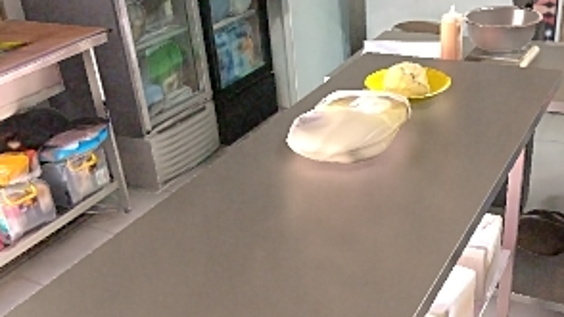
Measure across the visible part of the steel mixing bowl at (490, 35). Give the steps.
True size ≈ 19.9 cm
Edge pixels: (468, 28), (535, 28)
Size in pixels = 535 − 468 = 67 px
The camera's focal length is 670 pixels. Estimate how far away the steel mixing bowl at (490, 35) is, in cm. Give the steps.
Depth = focal length × true size / size in pixels = 670 × 19.9 / 67 = 199.0 cm
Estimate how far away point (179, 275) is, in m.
1.123
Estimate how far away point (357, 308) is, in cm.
101.6
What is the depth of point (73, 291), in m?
1.106
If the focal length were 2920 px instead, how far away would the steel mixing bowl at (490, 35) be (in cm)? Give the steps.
Depth = focal length × true size / size in pixels = 2920 × 19.9 / 67 = 867.3 cm
